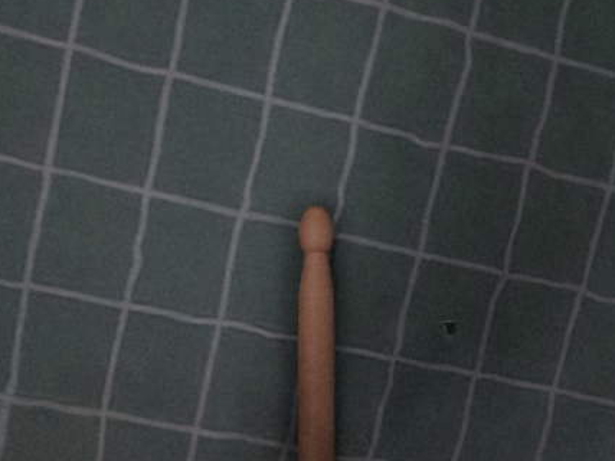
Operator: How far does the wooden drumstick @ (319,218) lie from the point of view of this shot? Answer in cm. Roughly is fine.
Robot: 12 centimetres
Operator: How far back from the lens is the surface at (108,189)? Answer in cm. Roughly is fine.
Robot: 13 centimetres
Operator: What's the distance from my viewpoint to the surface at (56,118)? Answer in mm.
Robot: 136 millimetres
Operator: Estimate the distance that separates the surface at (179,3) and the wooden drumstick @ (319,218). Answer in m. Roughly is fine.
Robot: 0.10 metres
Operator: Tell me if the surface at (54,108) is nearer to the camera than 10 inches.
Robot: Yes
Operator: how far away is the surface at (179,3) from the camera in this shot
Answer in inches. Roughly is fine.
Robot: 5 inches
